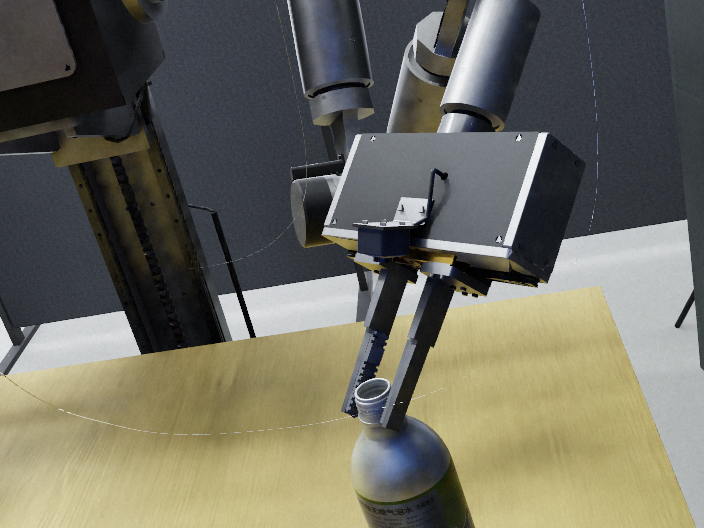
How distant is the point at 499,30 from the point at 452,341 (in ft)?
1.725

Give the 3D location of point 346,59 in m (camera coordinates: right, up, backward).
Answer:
(-0.005, 0.184, -0.793)

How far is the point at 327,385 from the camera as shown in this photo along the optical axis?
1.010 meters

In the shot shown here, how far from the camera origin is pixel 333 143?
96.55 inches

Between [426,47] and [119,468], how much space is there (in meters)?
0.576

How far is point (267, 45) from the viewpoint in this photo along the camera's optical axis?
2330mm

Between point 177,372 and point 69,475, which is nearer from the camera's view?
point 69,475

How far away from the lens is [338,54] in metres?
0.792

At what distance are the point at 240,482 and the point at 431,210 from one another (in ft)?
1.511

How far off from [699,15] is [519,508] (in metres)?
1.086

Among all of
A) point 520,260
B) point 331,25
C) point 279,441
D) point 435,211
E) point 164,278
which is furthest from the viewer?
point 164,278

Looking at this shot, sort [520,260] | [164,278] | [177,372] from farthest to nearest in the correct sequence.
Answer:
[164,278] > [177,372] > [520,260]

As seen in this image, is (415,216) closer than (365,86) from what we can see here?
Yes

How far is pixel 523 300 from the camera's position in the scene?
1.081 metres

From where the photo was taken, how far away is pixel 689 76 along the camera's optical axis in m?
1.655

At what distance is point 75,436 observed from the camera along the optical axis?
1024 millimetres

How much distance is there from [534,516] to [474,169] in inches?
14.85

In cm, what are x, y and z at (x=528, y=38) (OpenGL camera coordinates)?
(11.4, 14.6, -57.7)

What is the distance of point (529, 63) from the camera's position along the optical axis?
2.325 metres

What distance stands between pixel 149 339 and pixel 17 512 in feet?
1.566

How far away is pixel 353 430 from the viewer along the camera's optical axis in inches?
36.60

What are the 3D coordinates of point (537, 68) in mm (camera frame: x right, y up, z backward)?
(482, 509, -2330)

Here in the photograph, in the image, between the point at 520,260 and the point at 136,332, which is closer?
the point at 520,260
